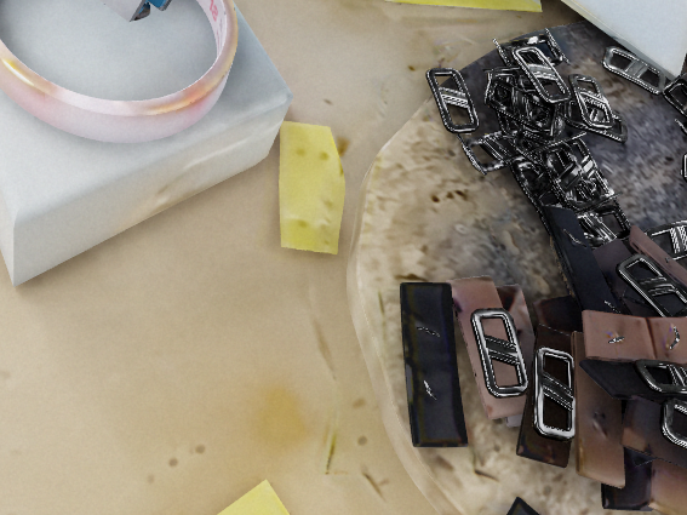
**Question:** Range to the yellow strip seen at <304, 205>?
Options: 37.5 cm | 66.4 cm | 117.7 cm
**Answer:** 37.5 cm

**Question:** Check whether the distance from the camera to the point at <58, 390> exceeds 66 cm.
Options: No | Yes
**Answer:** No

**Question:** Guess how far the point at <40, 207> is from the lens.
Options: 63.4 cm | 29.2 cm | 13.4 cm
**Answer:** 29.2 cm

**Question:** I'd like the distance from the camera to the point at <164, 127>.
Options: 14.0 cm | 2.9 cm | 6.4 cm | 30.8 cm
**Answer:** 30.8 cm

